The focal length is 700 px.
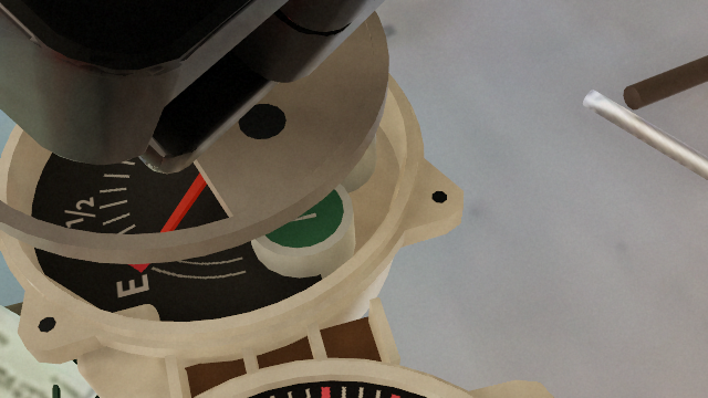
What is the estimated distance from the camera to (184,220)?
0.157 meters

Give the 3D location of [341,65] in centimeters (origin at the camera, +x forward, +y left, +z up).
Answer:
(13.7, 0.2, 2.6)

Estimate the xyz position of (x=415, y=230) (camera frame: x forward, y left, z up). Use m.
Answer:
(0.145, -0.013, -0.007)

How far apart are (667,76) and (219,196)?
15.6 centimetres

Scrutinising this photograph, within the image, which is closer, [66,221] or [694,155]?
[66,221]

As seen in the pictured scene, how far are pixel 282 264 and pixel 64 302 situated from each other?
0.138ft

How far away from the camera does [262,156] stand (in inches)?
4.89

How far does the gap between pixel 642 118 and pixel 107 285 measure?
0.156 metres

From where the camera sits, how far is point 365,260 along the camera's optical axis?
136 mm

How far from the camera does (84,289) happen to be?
14.7 centimetres

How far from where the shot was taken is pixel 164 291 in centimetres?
14.6

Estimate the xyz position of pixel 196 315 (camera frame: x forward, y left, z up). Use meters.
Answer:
(0.143, 0.032, -0.024)

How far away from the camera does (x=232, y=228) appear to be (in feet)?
0.377

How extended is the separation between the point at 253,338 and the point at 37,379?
6.6cm

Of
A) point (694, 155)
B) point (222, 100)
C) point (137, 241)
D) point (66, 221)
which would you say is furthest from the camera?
point (694, 155)

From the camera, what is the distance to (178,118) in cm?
5.8

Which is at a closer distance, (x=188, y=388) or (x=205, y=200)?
(x=188, y=388)

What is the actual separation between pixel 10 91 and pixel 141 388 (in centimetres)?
12.0

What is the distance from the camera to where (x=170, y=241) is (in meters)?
0.113

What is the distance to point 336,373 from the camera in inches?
4.83

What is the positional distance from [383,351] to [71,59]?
11.4 cm

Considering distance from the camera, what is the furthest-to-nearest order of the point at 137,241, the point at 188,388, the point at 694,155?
1. the point at 694,155
2. the point at 188,388
3. the point at 137,241

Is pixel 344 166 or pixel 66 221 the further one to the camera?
pixel 66 221
